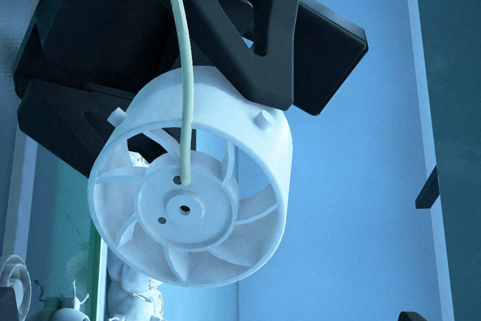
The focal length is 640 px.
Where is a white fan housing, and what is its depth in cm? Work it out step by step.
Position in the image: (187, 246)
Edges: (113, 111), (287, 203)
Apparent span = √((287 − 113)² + (203 − 111)²) = 197 px
True span ≈ 4.9 cm
Distance = focal length × true span ÷ apparent span = 640 × 4.9 ÷ 197 = 15.9 cm
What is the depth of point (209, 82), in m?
0.17
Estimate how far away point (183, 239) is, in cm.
16.6
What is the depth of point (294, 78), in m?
0.29
